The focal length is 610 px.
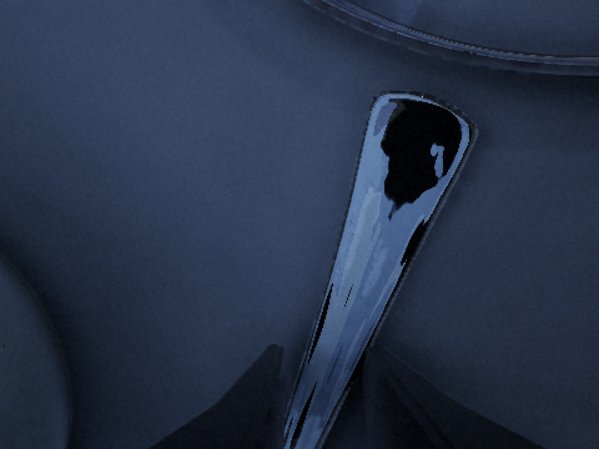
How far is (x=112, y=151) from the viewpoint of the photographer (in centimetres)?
12.4

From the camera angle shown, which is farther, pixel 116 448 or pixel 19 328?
pixel 116 448

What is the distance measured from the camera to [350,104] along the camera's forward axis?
0.106 m

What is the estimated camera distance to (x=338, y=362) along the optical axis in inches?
4.47

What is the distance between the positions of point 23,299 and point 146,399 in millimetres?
35

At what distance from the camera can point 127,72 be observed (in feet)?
0.391

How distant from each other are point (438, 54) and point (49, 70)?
0.081 metres

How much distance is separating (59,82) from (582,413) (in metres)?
0.117

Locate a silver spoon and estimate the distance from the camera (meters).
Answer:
(386, 226), 0.107 meters

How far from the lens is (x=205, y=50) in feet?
0.370

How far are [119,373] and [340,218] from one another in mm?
65

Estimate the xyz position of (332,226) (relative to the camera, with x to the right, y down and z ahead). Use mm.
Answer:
(6, 0, 113)

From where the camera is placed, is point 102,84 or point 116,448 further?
point 116,448

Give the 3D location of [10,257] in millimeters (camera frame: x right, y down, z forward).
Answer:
(-66, 8, 140)

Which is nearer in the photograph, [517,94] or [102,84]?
[517,94]

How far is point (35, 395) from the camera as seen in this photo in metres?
0.114

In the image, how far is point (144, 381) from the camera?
0.136 metres

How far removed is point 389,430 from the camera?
85mm
